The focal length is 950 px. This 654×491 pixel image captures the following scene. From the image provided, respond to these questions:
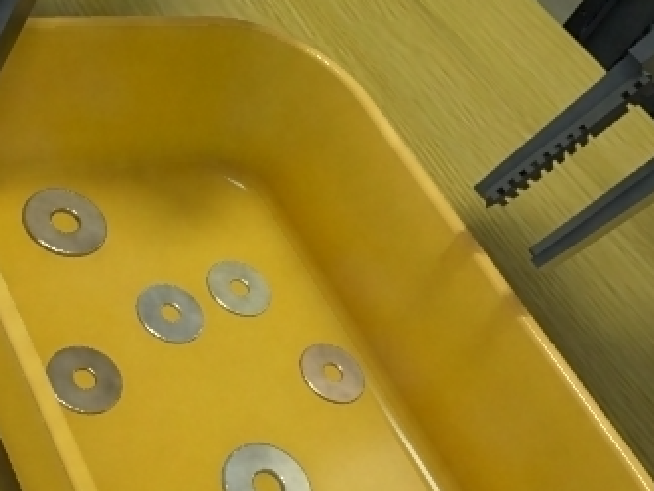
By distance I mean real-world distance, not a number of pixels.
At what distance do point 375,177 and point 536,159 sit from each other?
64mm

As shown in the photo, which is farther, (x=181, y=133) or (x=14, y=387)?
(x=181, y=133)

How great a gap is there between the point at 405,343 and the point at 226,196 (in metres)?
0.092

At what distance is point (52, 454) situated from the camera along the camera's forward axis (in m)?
0.212

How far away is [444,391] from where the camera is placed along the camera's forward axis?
326 mm

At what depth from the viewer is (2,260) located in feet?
0.990

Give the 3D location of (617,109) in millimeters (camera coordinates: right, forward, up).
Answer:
(81, 294, 38)

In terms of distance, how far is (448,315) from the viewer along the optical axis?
0.325m

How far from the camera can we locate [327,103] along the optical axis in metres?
0.356

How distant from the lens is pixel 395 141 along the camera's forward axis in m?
0.339

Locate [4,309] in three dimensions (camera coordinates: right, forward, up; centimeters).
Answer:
(-7.6, 21.7, -1.5)

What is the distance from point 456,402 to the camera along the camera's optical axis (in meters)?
0.323

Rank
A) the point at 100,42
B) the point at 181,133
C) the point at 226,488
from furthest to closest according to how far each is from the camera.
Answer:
the point at 181,133, the point at 100,42, the point at 226,488

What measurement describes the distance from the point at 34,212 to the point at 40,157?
0.022m

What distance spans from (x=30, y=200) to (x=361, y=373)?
13.2cm

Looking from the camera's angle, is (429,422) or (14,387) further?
(429,422)

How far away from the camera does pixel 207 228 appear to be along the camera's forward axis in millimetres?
356
